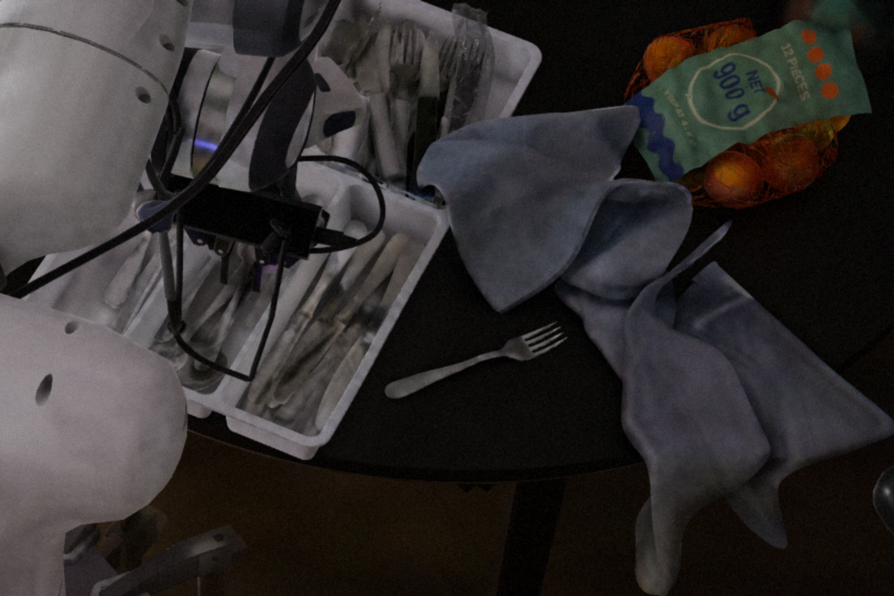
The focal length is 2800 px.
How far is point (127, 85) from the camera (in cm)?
155.7
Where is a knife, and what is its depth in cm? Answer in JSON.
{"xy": [283, 393], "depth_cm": 230.1}
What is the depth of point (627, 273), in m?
2.39
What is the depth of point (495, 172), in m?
2.41
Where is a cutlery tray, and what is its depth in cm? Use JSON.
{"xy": [421, 227], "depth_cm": 241.5}
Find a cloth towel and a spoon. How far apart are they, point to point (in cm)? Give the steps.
Cloth towel: pixel (540, 206), depth ≈ 237.7 cm
Spoon: pixel (223, 325), depth ≈ 234.3 cm
Difference across the image ≈ 28.7 cm
Depth difference = 237.7 − 234.3 = 3.4 cm
Distance = √(difference across the image² + depth difference²) = √(28.7² + 3.4²) = 28.9 cm
